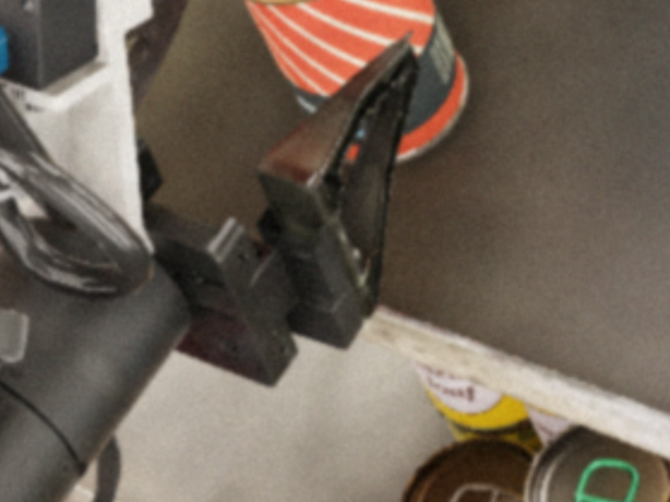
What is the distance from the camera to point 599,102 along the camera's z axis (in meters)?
0.973

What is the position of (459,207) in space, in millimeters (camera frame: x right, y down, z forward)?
(38, -13, 967)

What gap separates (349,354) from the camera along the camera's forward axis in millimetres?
1314

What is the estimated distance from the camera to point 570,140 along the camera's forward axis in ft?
3.178

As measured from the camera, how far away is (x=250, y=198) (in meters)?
0.994

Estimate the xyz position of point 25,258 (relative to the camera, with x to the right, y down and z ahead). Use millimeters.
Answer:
(-83, 2, 838)

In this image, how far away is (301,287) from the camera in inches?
34.48

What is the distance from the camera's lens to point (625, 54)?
981mm

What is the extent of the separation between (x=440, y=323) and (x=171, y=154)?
4.78 inches

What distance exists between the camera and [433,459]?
1157 mm

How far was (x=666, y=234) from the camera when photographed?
938mm

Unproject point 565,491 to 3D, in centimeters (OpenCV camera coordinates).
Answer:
(7.6, 8.0, 104.9)

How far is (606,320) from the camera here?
0.928m
